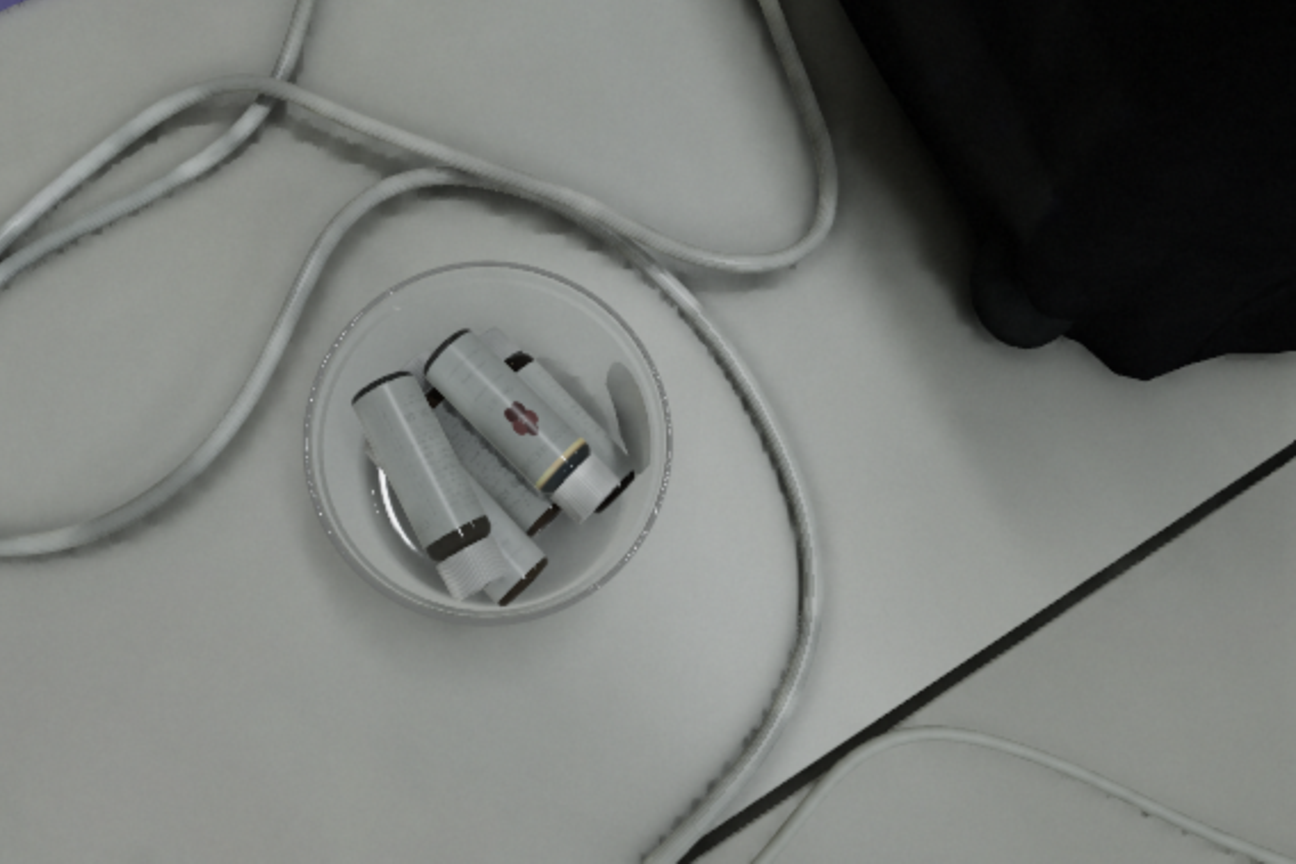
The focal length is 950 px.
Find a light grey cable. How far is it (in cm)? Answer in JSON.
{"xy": [270, 87], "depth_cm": 38.4}
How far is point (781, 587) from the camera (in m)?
0.359
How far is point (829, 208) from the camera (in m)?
0.394
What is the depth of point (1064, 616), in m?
0.359
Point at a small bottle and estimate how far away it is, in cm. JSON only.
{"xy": [503, 409], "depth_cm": 32.7}
